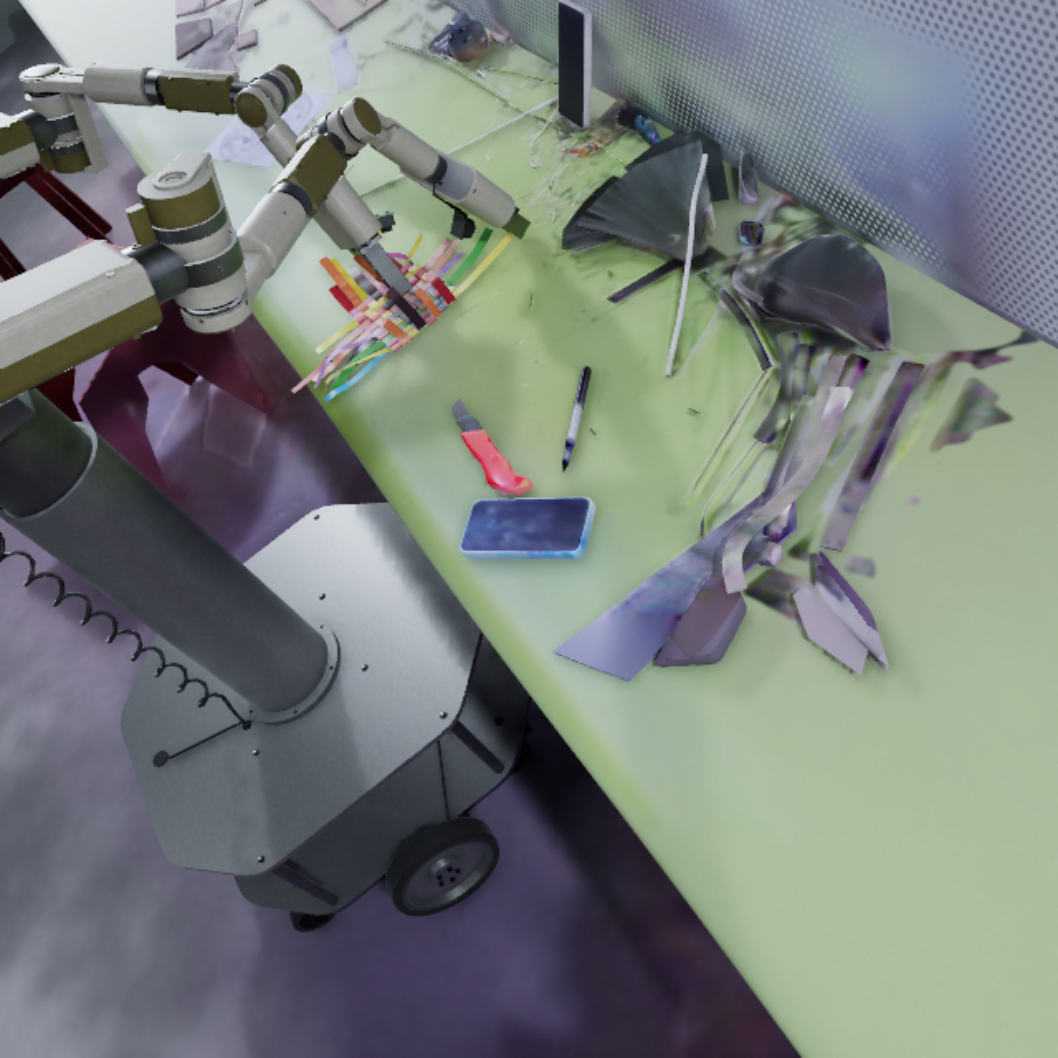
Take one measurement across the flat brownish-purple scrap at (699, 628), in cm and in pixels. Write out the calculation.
Physical size ≈ 5.7 cm
Opposite edges: (681, 617), (728, 647)
Size in the image = √((728 − 681)² + (647 − 617)²) = 56 px
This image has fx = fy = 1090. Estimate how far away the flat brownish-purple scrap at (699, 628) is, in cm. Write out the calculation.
Distance = focal length × physical size ÷ size in the image = 1090 × 5.7 ÷ 56 = 110.9 cm
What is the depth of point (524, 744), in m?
1.907
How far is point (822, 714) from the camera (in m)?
0.979
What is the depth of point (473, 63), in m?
1.851
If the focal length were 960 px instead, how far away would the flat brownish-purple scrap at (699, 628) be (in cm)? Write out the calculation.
Distance = focal length × physical size ÷ size in the image = 960 × 5.7 ÷ 56 = 97.7 cm
